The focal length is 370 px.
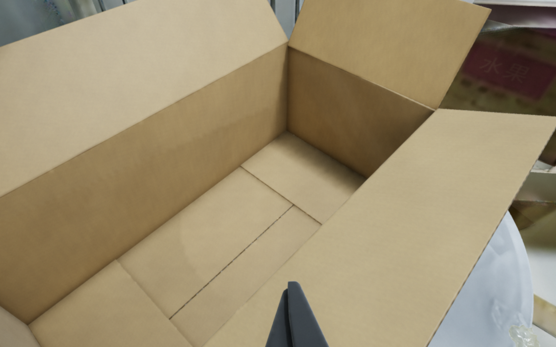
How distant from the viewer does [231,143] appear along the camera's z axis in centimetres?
53.1

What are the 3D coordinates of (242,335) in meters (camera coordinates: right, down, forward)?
(-0.023, 0.103, 0.235)

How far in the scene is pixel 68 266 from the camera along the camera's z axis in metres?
0.42

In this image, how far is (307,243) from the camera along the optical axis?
288 mm

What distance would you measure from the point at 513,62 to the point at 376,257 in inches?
25.96

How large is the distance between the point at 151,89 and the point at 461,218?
0.32 m

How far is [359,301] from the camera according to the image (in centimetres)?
23.1

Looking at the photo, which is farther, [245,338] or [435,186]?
[435,186]

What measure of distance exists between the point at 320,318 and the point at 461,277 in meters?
0.09

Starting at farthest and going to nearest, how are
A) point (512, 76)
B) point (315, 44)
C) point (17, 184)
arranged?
1. point (512, 76)
2. point (315, 44)
3. point (17, 184)

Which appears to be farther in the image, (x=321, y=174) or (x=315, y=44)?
(x=321, y=174)

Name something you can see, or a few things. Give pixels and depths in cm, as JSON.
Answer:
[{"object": "brown cardboard scraps", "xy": [552, 320], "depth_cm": 100.7}]

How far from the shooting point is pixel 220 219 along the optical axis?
51.3 centimetres

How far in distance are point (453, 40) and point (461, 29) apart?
0.042ft

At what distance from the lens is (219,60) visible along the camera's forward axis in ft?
1.47

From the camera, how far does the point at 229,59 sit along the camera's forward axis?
456 mm

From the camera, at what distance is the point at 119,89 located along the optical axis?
1.249 ft

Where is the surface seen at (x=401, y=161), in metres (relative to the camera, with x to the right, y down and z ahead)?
(0.115, -0.011, 0.345)
